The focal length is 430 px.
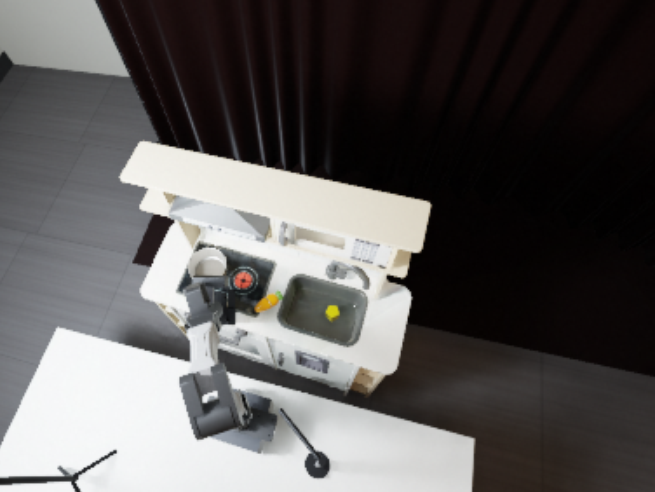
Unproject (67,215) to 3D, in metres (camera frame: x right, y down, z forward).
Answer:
(-1.356, -0.161, 2.041)

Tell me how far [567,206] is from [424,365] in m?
0.964

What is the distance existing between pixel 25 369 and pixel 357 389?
1425 mm

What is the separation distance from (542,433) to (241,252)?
1275 mm

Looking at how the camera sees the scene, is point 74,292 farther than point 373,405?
Yes

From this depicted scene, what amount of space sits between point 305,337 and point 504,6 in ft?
3.694

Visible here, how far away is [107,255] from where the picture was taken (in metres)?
1.948

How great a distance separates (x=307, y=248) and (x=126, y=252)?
1.275 m

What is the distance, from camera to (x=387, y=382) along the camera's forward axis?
1.757 meters

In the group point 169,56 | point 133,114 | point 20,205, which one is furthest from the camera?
point 133,114

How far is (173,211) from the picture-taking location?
3.583 ft

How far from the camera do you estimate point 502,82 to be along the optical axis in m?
1.623

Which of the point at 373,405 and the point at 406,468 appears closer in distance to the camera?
the point at 406,468

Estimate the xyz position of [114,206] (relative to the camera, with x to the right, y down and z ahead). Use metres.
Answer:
(-1.110, -0.206, 2.076)

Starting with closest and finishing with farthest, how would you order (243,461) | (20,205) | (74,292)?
(243,461) → (74,292) → (20,205)

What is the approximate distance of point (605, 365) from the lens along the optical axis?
72.20 inches

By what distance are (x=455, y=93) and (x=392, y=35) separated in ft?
1.116

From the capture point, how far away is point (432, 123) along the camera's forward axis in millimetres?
1772

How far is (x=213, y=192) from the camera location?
990 mm

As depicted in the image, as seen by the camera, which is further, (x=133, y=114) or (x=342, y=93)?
(x=133, y=114)

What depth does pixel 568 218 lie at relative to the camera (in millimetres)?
2105

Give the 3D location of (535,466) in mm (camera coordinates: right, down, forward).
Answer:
(706, 773, 1659)

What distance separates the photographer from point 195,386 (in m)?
0.774
